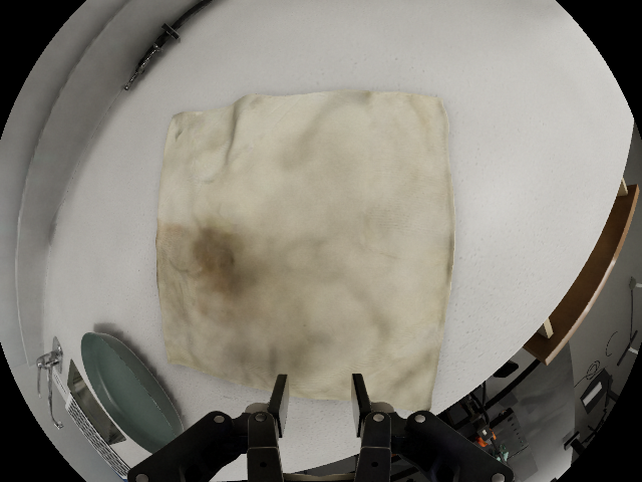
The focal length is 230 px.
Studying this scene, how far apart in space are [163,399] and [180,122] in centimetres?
33.9

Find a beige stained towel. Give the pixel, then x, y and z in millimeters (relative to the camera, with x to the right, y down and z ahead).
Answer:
(354,206), at (26, -27, 177)

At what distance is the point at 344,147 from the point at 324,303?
126 millimetres

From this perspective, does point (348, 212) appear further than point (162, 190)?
No

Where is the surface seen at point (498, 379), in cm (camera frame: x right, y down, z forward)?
(108.6, 84.6, 94.7)

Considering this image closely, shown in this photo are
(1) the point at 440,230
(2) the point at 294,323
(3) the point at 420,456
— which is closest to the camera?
(3) the point at 420,456

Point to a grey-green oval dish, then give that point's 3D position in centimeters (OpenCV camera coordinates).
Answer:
[158,422], at (-26.1, 29.2, 22.6)

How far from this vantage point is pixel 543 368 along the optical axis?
20.9 centimetres

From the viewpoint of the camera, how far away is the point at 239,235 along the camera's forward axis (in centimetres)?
19.1

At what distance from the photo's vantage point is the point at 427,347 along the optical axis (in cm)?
17.0

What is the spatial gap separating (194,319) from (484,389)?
42.3cm

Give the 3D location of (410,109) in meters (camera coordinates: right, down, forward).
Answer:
(0.076, -0.110, 0.164)

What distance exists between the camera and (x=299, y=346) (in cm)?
18.7

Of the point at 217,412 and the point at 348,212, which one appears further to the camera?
the point at 348,212

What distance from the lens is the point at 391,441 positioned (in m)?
0.073

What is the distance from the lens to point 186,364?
209mm

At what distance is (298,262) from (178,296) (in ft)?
0.447

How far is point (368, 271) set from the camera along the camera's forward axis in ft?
0.578

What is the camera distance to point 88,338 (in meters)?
0.220
